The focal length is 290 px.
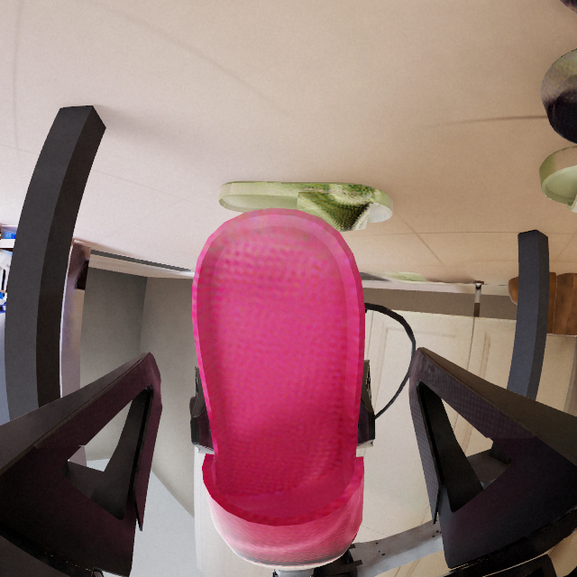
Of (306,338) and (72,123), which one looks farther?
(72,123)

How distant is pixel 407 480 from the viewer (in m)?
0.85

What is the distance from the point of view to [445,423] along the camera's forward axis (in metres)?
0.08

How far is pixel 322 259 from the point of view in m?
0.12

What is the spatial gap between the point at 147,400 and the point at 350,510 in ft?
0.34

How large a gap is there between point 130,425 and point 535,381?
50.4 centimetres

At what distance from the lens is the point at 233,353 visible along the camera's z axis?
0.13 metres

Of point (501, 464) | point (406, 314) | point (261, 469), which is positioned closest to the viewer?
point (261, 469)

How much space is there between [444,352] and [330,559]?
2.958 feet

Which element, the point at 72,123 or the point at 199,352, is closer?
the point at 199,352

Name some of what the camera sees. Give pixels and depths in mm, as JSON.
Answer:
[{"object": "pink slipper", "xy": [276, 344], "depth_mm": 126}]

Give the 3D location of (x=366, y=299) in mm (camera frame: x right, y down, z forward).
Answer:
(435, 63, 1554)

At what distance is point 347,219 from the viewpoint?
0.35 metres

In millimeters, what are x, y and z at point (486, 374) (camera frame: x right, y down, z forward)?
(648, 282, 752)

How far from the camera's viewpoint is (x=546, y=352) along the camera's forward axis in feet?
2.04

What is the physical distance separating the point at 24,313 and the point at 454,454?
29.6 cm

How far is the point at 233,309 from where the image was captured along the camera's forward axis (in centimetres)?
12.5

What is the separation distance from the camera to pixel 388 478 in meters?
0.90
